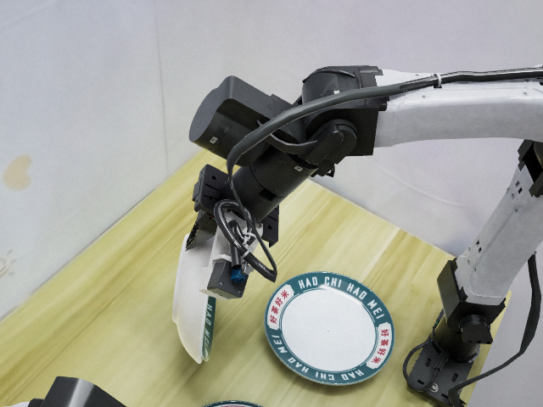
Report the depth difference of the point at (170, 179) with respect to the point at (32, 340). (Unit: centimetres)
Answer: 24.2 centimeters.
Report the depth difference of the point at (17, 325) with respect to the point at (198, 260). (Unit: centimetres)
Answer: 13.8 centimeters.
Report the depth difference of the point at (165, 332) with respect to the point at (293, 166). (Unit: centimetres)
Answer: 26.8 centimeters.
